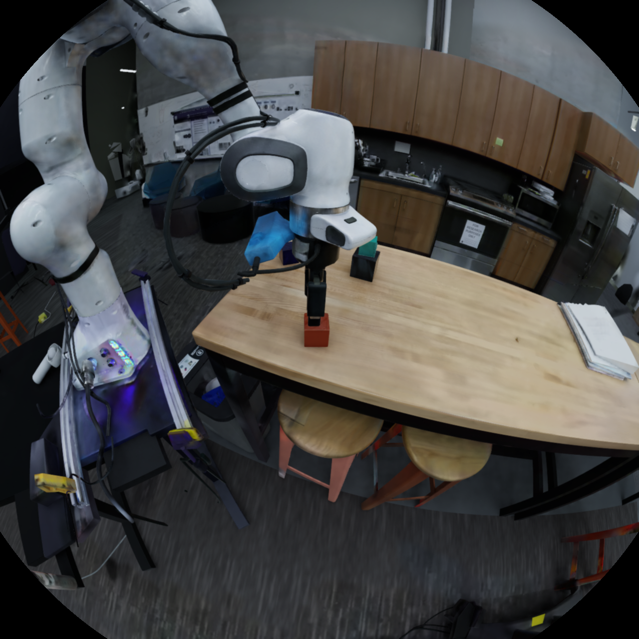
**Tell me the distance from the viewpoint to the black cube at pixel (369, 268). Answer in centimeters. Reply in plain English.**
It's about 69.7 cm away.

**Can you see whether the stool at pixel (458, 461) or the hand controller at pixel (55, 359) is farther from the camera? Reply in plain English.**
The stool is the more distant one.

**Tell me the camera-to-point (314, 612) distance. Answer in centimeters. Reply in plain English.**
66.0 cm, roughly.

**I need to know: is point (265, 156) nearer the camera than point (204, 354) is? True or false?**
True.

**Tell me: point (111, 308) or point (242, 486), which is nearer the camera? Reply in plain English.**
Point (111, 308) is nearer.

